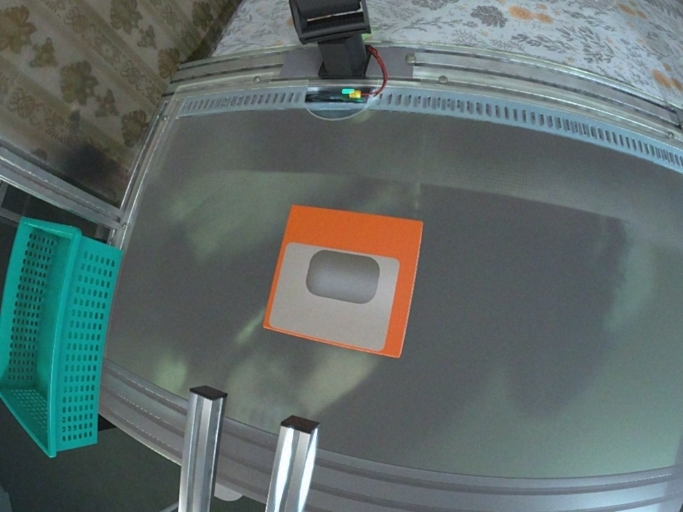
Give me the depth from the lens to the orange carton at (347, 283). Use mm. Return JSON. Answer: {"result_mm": 255}
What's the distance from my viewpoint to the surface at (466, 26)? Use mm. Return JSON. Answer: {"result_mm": 365}
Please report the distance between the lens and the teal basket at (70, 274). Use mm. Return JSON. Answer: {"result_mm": 296}
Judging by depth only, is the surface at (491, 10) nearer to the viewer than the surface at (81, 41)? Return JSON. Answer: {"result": false}
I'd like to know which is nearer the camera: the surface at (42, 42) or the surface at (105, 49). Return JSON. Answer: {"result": "surface at (42, 42)"}
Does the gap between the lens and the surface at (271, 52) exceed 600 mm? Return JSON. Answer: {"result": false}
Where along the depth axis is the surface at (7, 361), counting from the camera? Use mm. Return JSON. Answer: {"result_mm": 324}
